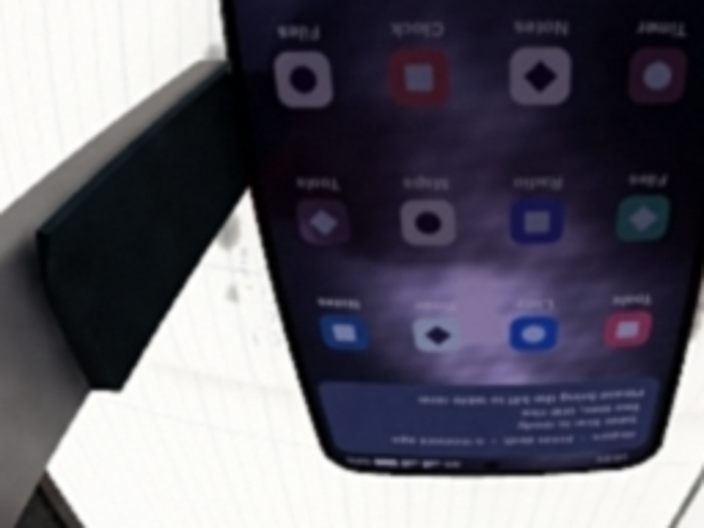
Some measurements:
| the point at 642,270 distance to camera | 9.4 cm |
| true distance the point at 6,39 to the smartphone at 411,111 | 11.9 cm |
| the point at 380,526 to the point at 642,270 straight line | 18.8 cm |
